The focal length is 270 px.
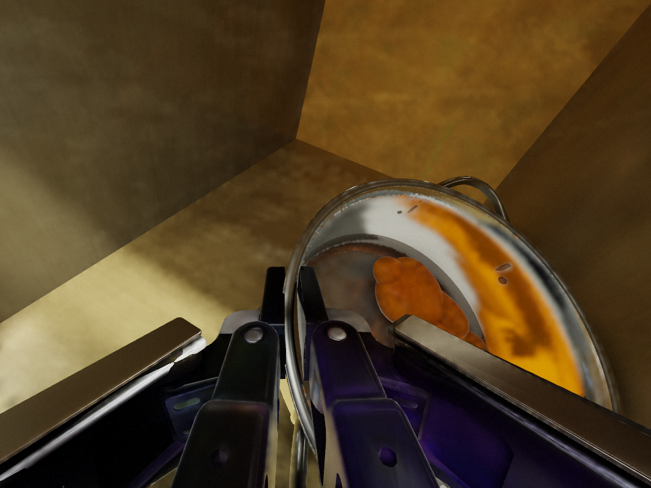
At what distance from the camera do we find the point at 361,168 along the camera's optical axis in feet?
1.207

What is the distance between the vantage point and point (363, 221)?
5.97 inches

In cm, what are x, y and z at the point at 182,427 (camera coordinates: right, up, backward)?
(-3.3, -4.1, -5.8)

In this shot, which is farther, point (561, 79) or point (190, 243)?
point (561, 79)

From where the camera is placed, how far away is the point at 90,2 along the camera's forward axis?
9.5 cm

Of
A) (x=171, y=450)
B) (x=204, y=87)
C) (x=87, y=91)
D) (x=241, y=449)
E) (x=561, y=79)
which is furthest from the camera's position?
(x=561, y=79)

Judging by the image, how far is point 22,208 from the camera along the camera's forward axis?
105mm

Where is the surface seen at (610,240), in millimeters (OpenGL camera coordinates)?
(141, 4, -164)

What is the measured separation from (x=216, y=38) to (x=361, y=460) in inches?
9.06

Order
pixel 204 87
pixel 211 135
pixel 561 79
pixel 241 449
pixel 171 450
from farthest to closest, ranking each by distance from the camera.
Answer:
pixel 561 79
pixel 211 135
pixel 204 87
pixel 171 450
pixel 241 449

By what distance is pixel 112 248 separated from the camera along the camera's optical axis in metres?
0.166

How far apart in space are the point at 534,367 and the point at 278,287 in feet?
0.419

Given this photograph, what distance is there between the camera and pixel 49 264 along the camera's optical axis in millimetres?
129

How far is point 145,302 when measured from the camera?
0.152 meters

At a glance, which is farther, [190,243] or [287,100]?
[287,100]

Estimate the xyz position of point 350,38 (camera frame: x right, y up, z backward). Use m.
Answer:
(0.022, 0.234, -0.296)

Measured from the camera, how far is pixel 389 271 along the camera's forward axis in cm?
14.8

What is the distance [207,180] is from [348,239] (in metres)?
0.150

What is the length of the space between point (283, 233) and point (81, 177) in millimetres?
146

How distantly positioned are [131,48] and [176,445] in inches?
6.85

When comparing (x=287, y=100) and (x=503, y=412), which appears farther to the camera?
(x=287, y=100)

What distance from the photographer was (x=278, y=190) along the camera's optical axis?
0.910 feet

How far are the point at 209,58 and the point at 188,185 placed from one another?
9.7cm
